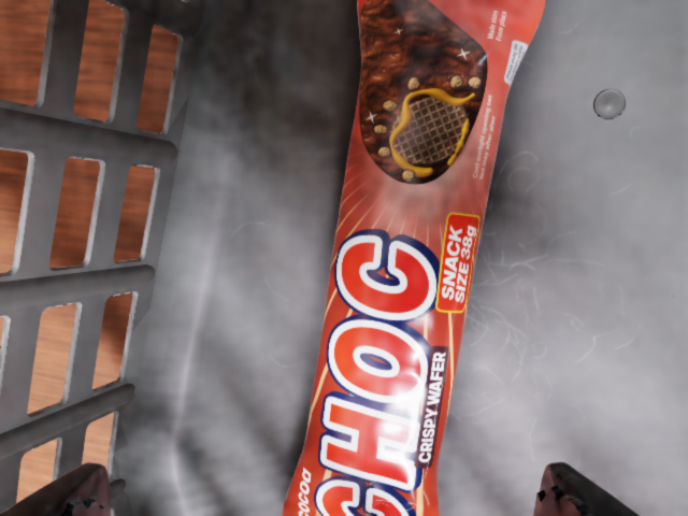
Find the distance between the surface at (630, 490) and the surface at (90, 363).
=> 151 millimeters
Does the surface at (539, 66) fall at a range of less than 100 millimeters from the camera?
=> no
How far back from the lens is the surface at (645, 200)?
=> 168 millimeters
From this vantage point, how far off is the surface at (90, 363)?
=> 171 millimeters
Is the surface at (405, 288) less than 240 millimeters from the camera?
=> yes
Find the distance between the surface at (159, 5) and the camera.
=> 160 millimeters
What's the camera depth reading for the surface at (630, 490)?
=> 175 millimeters
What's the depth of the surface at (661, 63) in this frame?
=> 165 millimeters
